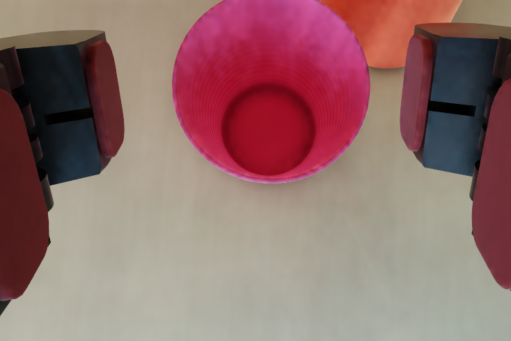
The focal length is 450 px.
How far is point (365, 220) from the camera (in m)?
0.254
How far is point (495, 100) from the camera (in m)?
0.085
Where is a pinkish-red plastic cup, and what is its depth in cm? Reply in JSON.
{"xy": [240, 75], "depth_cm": 23.4}
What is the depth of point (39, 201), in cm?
9.2
